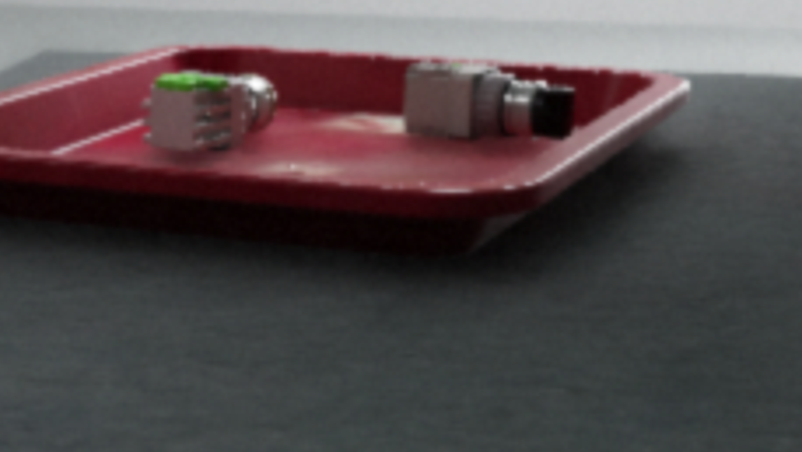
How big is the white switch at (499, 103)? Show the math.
True span ~ 7.4 cm
Opposite edges: (403, 103), (573, 103)
Apparent span = 573 - 403 = 170 px
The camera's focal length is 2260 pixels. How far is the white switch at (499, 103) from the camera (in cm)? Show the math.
Depth = focal length * true span / apparent span = 2260 * 7.4 / 170 = 98.4 cm
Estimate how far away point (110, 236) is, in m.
0.80
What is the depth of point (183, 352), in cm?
64.3
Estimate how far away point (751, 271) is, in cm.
74.7
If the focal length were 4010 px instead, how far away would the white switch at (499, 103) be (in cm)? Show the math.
Depth = focal length * true span / apparent span = 4010 * 7.4 / 170 = 174.6 cm
